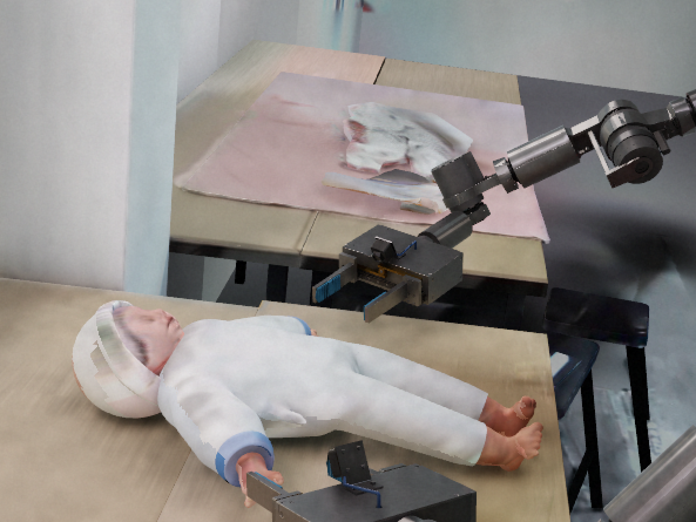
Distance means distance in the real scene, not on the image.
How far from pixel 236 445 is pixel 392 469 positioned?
17.4 centimetres

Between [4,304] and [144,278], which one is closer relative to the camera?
[4,304]

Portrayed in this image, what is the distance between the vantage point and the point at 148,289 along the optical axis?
5.934ft

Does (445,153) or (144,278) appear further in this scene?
(445,153)

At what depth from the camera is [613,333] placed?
261.4 centimetres

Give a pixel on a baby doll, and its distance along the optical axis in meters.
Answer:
(225, 385), 1.244 meters

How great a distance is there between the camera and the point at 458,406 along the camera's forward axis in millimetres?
1325

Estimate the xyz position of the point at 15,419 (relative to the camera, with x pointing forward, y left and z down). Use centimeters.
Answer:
(130.7, 35.2, 16.9)

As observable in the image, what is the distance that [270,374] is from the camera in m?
1.257

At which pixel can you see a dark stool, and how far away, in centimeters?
[578, 345], 247.9 centimeters

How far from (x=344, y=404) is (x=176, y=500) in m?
0.193

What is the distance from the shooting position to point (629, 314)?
2.725m

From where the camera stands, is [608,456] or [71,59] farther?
[608,456]

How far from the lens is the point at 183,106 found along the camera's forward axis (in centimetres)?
273.9

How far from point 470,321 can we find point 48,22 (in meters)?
0.875

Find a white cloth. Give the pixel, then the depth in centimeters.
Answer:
(394, 182), 229.4 centimeters

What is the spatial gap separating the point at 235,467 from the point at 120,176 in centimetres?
58.9

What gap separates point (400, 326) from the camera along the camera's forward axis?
164.2cm

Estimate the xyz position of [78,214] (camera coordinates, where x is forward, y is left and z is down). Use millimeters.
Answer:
(1633, 359, -63)

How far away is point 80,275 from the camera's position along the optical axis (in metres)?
1.662
